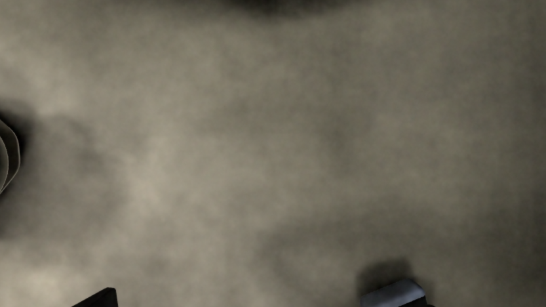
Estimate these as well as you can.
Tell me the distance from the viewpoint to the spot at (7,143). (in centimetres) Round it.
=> 14 centimetres
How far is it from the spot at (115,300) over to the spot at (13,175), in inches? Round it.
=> 4 inches
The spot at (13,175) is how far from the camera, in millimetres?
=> 145 millimetres
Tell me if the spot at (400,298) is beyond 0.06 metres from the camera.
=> Yes
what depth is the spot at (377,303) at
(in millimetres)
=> 143 millimetres
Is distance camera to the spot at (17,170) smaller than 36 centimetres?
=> Yes
